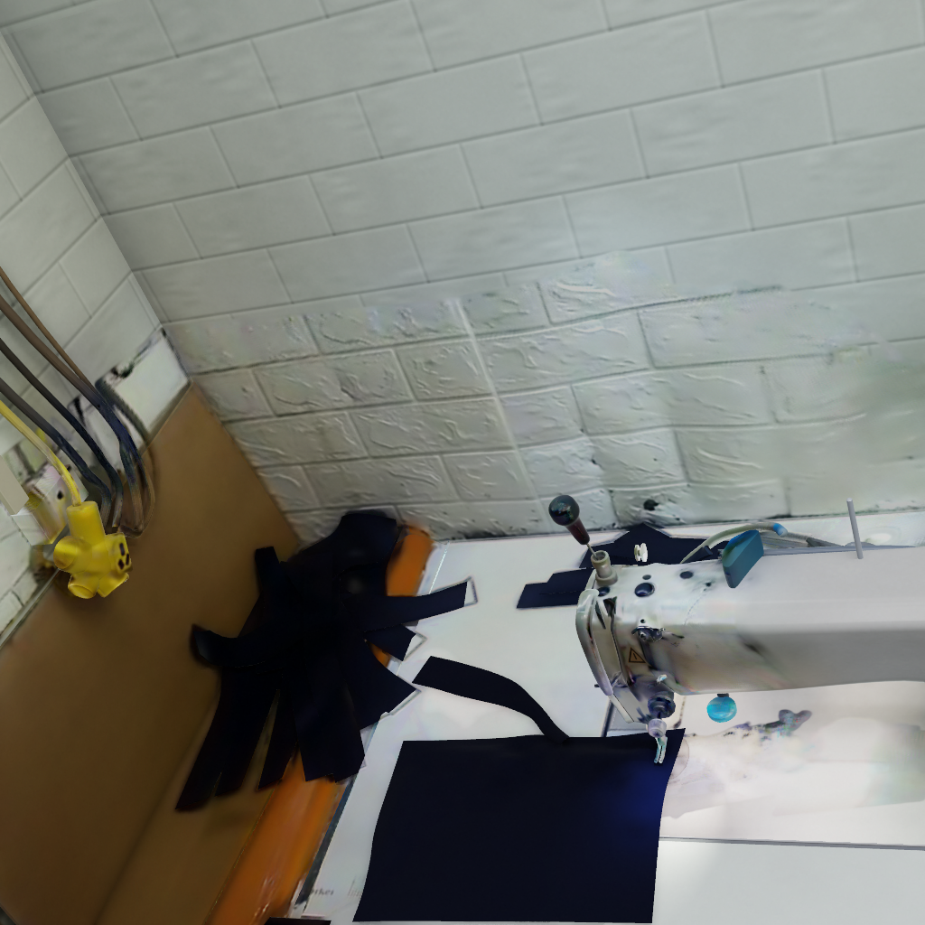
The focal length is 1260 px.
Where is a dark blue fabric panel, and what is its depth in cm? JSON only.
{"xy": [459, 857], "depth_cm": 115.6}
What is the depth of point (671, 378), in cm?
131.8
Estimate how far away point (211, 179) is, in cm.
131.6
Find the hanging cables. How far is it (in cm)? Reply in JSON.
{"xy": [136, 527], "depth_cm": 134.1}
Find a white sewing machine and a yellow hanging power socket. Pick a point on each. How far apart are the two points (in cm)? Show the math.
White sewing machine: pixel (724, 609), depth ≈ 99.9 cm
Yellow hanging power socket: pixel (90, 555), depth ≈ 122.2 cm
Gap across the image ≈ 57.1 cm
Depth gap = 122.2 − 99.9 = 22.3 cm
Straight-line distance = √(gap across the image² + depth gap²) = √(57.1² + 22.3²) = 61.3 cm
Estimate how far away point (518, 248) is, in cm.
126.8
